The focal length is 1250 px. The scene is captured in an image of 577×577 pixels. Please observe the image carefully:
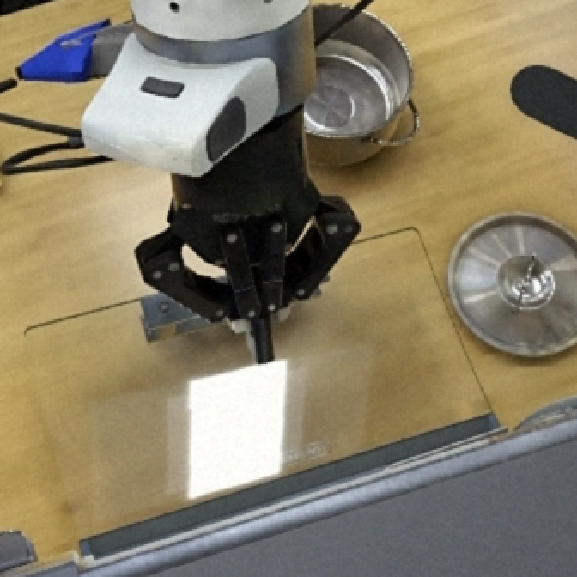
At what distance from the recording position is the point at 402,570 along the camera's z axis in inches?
24.31

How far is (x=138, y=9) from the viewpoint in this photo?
59.7cm

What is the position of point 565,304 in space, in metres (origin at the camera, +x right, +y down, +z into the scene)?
(0.212, 0.013, 0.949)

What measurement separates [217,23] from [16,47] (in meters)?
0.473

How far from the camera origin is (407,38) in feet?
3.410

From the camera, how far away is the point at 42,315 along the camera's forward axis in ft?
3.019

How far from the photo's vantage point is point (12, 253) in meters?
0.938

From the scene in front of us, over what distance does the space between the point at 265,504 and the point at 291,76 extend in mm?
312

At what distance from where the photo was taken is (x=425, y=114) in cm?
101.2

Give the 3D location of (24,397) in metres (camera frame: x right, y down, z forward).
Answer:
(-0.185, 0.077, 0.895)

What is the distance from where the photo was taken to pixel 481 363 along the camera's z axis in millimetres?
929

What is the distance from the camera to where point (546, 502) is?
63.8 cm

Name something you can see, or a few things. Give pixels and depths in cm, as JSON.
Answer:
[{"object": "silver metal lid", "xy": [557, 296], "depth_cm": 94.8}]
